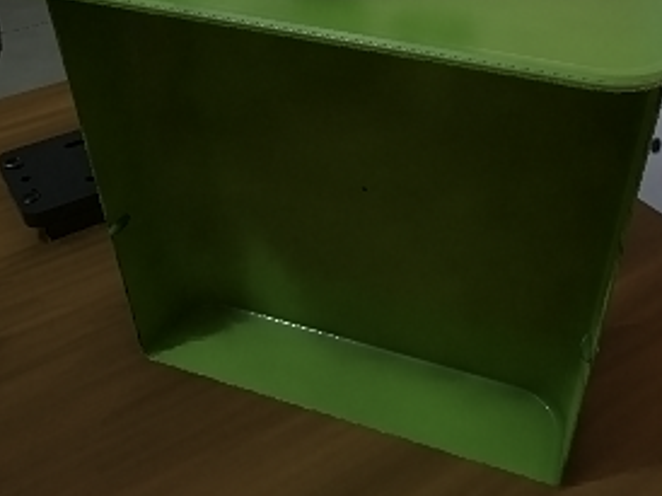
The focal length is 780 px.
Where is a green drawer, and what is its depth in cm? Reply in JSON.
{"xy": [421, 279], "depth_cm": 32.5}
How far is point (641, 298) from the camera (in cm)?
39.4
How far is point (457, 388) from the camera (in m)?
0.344
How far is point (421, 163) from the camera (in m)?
0.290
